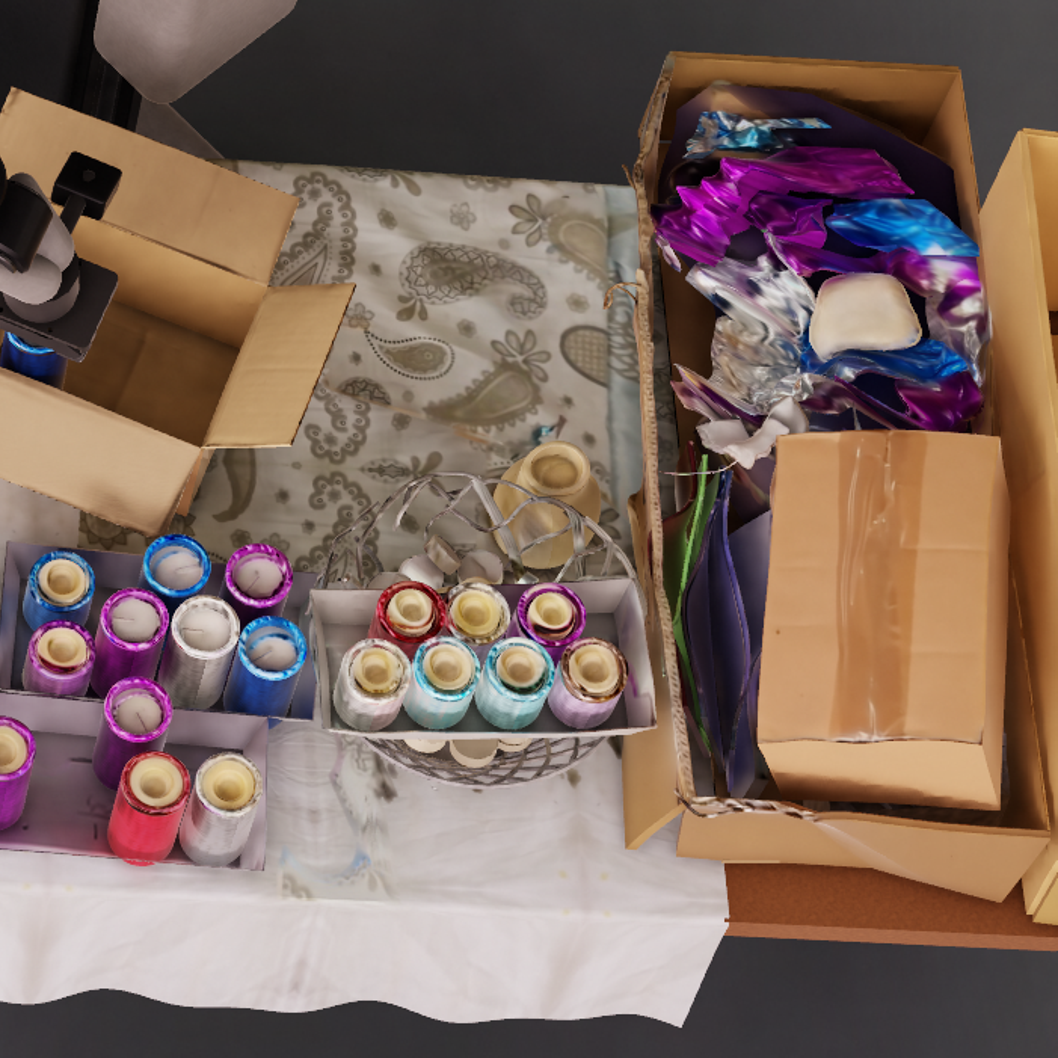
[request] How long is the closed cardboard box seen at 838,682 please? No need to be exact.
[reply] Roughly 1 foot at its longest.
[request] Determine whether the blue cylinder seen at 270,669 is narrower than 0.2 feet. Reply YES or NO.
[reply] YES.
